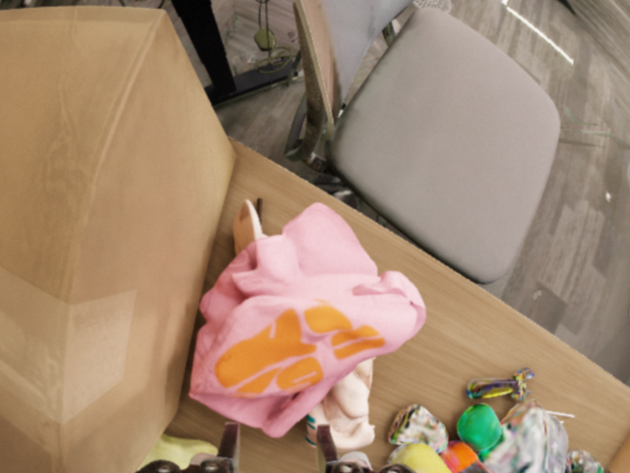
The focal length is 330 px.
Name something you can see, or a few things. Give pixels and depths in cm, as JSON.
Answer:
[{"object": "pink shirt", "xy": [332, 315], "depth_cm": 23.3}, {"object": "wrench", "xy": [489, 387], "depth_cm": 37.4}, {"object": "crumpled wrapper", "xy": [425, 427], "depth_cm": 37.0}]

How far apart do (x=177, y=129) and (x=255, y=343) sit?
0.541 ft

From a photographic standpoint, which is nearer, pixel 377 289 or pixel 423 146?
pixel 377 289

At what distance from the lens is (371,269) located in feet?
0.974

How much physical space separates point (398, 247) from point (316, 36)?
0.819 feet

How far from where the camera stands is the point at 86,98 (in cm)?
11.1

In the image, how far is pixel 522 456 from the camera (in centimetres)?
31.9

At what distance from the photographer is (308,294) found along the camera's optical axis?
255 mm

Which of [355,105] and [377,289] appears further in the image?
[355,105]

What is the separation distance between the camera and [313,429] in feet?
0.948

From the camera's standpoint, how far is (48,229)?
10.8 cm

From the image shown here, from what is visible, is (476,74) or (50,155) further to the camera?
(476,74)

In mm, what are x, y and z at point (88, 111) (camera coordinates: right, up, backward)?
(-97, 52, -111)

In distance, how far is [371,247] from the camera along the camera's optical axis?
0.380 m

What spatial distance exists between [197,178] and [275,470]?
375mm

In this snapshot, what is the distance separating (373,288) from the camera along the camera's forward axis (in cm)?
25.5

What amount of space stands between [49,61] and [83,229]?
0.301 feet

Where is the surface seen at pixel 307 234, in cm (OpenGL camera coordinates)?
(-0.7, 0.2, -29.0)
